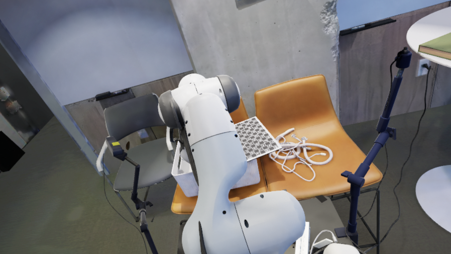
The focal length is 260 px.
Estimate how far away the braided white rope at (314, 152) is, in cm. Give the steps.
Actual span ≈ 15.7 cm
Edge pixels: (298, 145), (330, 160)
Apparent span = sqrt((330 - 298)^2 + (160 - 145)^2) = 35 px
Distance = focal length * actual span / apparent span = 260 * 15.7 / 35 = 116.6 cm
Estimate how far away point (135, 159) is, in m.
2.096
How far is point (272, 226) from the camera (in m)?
0.482
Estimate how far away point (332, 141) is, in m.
1.267
